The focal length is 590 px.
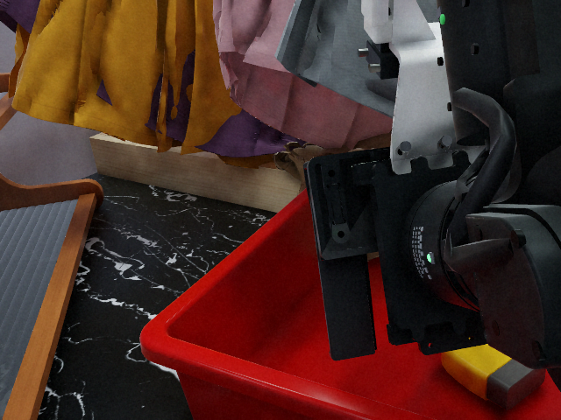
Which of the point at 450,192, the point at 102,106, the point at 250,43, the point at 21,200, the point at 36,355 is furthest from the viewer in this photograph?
the point at 21,200

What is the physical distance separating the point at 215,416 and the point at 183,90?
33.5 centimetres

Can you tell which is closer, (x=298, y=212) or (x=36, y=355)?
(x=36, y=355)

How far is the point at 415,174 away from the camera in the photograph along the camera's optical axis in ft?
0.903

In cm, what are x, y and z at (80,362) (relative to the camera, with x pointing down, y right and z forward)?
(11.7, -15.3, 45.3)

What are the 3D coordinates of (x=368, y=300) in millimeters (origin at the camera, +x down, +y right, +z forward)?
(46, 45, 301)

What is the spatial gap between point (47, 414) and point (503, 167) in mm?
368

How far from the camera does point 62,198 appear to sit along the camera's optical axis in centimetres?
69.7

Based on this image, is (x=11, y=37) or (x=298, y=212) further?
(x=11, y=37)

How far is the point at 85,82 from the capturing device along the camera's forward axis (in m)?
0.532

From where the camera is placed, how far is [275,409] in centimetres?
32.2

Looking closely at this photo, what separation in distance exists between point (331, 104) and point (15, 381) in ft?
1.232

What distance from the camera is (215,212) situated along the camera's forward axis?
675 mm

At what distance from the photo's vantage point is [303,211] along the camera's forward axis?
0.485m

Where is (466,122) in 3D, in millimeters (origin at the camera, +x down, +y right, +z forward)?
(-28, 60, 191)

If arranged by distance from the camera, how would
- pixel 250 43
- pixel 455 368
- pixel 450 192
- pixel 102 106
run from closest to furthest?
pixel 450 192 → pixel 455 368 → pixel 250 43 → pixel 102 106

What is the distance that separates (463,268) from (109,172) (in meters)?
0.724

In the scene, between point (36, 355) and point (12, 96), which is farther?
point (12, 96)

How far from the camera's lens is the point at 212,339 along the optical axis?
1.275 feet

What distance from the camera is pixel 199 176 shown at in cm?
70.4

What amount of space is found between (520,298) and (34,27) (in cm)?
52.7

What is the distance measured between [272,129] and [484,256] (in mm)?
510

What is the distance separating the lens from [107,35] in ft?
1.735
